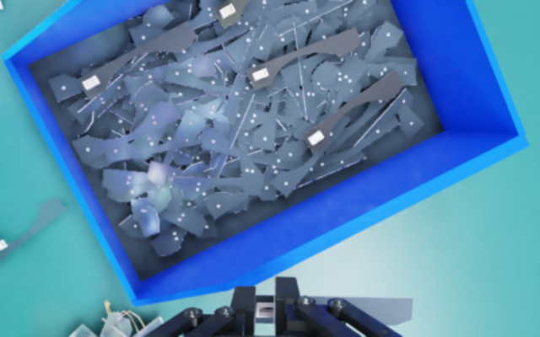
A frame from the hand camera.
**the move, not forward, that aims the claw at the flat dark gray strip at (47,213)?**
left by 11.4 centimetres, then up by 0.7 centimetres

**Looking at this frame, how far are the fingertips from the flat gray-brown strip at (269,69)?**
11.5 centimetres

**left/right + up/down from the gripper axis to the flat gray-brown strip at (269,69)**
right by 0.1 centimetres, then up by 8.1 centimetres

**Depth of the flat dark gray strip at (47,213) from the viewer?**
30.1 centimetres

